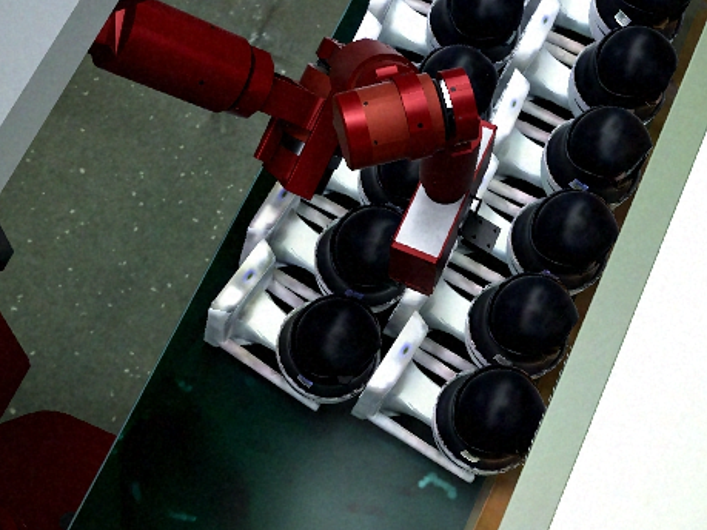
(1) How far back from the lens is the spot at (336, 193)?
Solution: 1.57 metres
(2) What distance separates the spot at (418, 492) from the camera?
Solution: 1.43 metres
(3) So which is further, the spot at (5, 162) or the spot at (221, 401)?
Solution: the spot at (221, 401)
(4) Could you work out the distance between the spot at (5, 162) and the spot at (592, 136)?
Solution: 0.96 metres
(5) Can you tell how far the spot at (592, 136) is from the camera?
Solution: 1.42 metres
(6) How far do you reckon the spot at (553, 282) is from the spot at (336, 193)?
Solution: 0.31 metres
